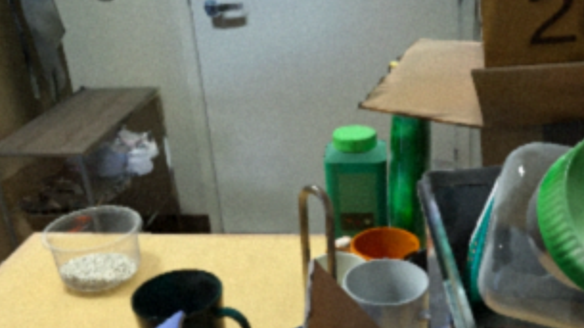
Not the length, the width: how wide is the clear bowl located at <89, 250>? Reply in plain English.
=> 12.7 centimeters wide.
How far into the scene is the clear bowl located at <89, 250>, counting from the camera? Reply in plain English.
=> Looks like 90.6 centimeters.
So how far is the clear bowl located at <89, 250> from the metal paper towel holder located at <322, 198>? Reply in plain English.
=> 54.7 centimeters
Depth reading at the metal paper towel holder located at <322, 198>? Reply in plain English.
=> Its depth is about 46.4 centimeters.
